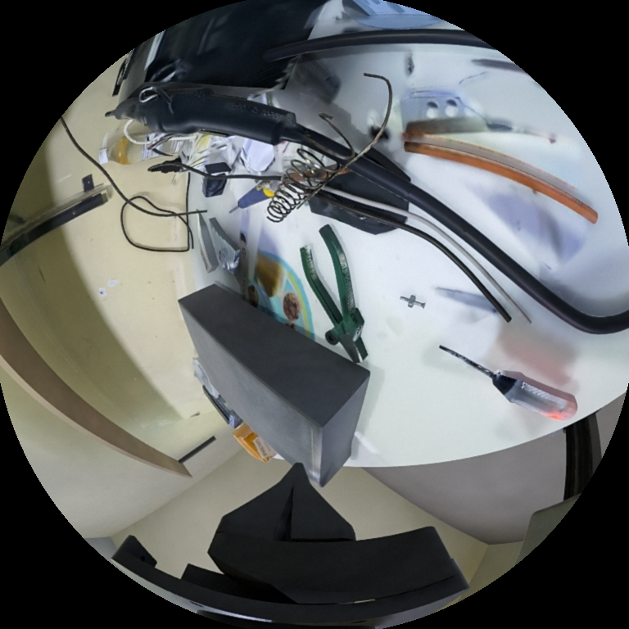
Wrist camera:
* **the green handled pliers near [350, 315] distance from viewpoint:** 8 inches.
* **the large dark grey box near [254, 363] distance from viewpoint:** 9 inches.
* **the spot at pixel [277, 323] distance from viewpoint:** 12 inches.
